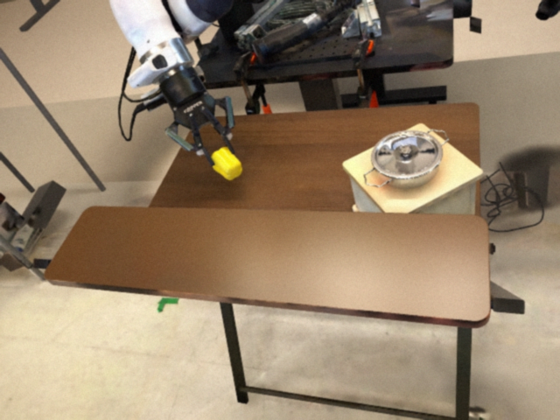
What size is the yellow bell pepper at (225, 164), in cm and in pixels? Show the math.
Real size ≈ 6.1 cm
Opposite edges: (215, 152), (236, 176)
Apparent size = sqrt((236 - 215)^2 + (176 - 152)^2) = 32 px
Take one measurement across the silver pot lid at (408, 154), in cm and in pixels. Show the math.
Real size ≈ 9.8 cm
Opposite edges: (371, 154), (441, 154)
Apparent size = 441 - 371 = 70 px
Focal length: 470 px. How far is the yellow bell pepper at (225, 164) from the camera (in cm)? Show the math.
Distance = focal length * real size / apparent size = 470 * 6.1 / 32 = 89.6 cm
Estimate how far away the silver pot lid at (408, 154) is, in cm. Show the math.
Distance = focal length * real size / apparent size = 470 * 9.8 / 70 = 65.8 cm
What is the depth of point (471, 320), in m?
0.50
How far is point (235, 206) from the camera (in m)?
0.90
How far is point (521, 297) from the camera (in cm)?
138.0
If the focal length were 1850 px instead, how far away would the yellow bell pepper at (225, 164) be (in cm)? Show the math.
Distance = focal length * real size / apparent size = 1850 * 6.1 / 32 = 352.7 cm
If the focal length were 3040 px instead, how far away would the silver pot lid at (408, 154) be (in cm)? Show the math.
Distance = focal length * real size / apparent size = 3040 * 9.8 / 70 = 425.6 cm
